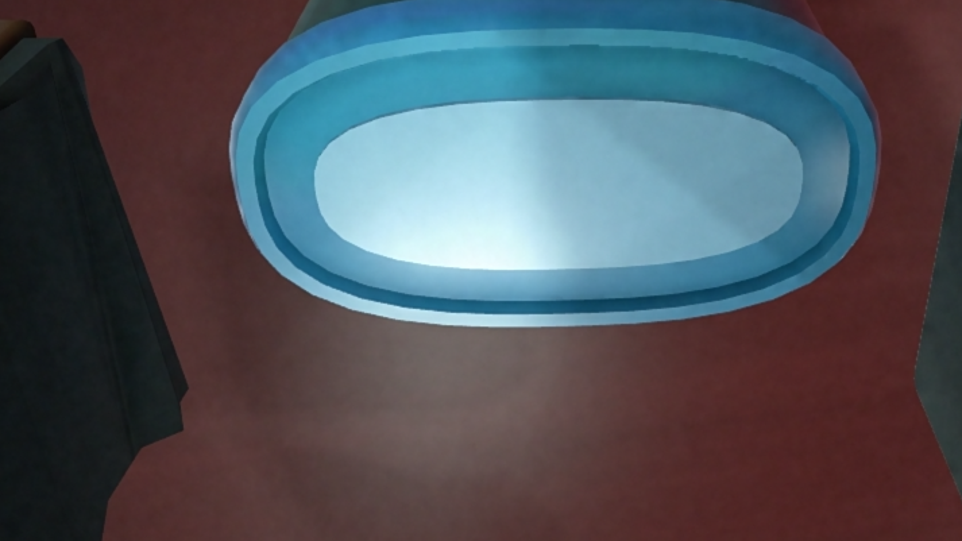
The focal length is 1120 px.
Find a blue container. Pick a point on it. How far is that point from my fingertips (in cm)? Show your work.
Where the fingertips would meet: pixel (546, 229), depth ≈ 6.8 cm
Blue container: pixel (646, 78), depth ≈ 6.6 cm
Forward = object depth - fingertip depth = 6.6 - 6.8 = -0.2 cm
Right of the fingertips ≈ 0.6 cm
Down from the fingertips ≈ -0.9 cm
Distance = √(forward² + right² + down²) = √((-0.2)² + 0.6² + (-0.9)²) = 1.1 cm
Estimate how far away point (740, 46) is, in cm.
6.5
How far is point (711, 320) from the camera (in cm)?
17.2
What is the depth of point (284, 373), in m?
0.172
